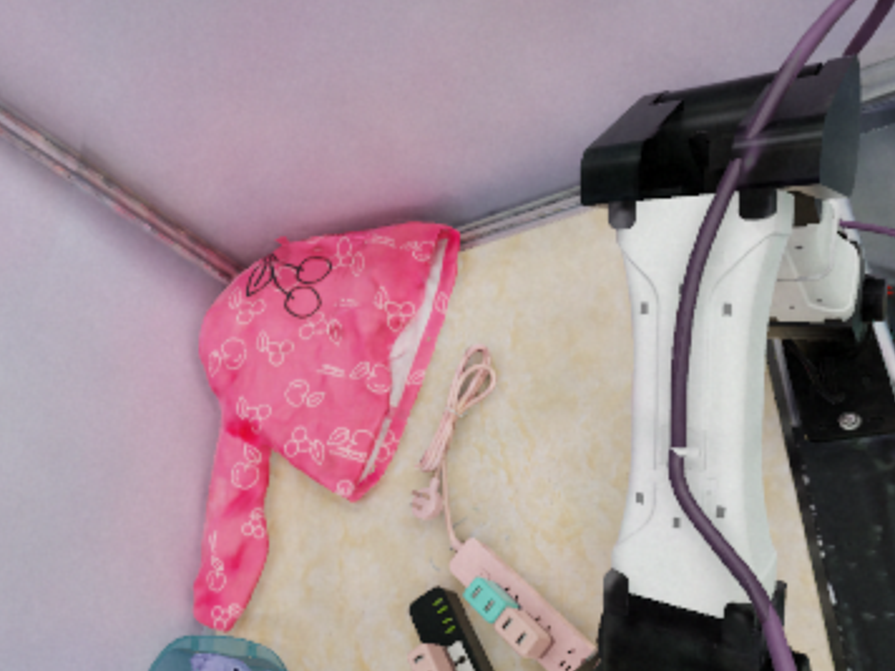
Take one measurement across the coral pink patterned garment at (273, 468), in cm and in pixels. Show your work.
Actual size ≈ 58.4 cm
Edges: (220, 630), (353, 231)
Apparent size = sqrt((353 - 220)^2 + (630 - 231)^2) = 421 px
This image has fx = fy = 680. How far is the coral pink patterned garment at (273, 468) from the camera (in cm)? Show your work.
Distance from the camera = focal length * actual size / apparent size = 680 * 58.4 / 421 = 94.3 cm
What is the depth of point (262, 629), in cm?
88.6
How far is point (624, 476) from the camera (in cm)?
69.4
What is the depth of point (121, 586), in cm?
86.6
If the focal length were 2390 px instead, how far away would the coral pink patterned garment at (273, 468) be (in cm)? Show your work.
Distance from the camera = focal length * actual size / apparent size = 2390 * 58.4 / 421 = 331.5 cm
